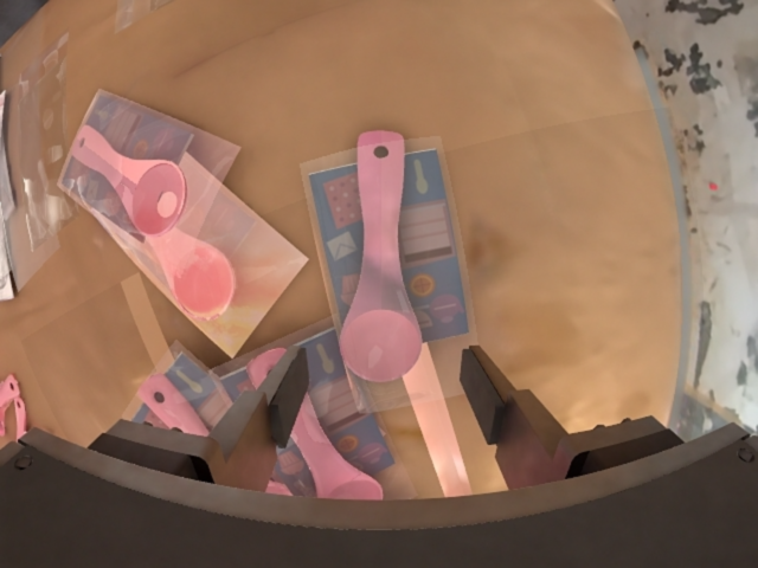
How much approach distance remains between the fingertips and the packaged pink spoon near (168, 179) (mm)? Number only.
22
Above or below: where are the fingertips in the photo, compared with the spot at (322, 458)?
above
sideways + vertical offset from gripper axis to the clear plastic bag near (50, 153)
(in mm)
left 225 and up 114
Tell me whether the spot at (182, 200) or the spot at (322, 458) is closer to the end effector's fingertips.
spot at (322, 458)
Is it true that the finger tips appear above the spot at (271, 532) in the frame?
yes
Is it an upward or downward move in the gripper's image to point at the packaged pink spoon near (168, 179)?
up
